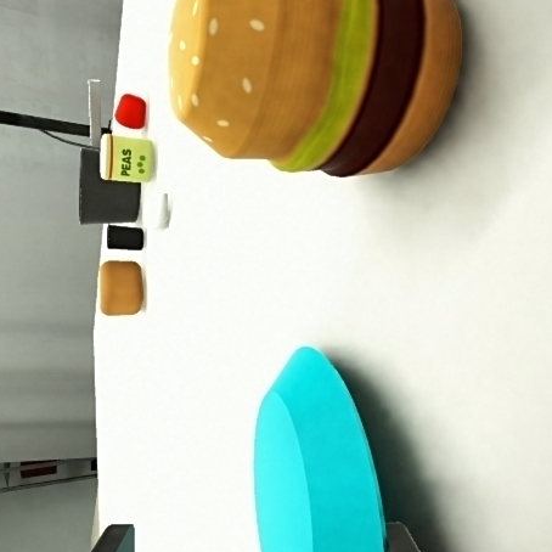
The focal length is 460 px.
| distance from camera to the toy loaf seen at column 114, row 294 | 0.509 m. |
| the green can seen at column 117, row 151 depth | 0.455 m. |
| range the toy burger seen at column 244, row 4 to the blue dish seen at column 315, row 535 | 0.119 m. |
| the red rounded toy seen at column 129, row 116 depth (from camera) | 0.512 m. |
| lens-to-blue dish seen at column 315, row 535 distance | 0.116 m. |
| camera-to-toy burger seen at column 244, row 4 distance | 0.085 m. |
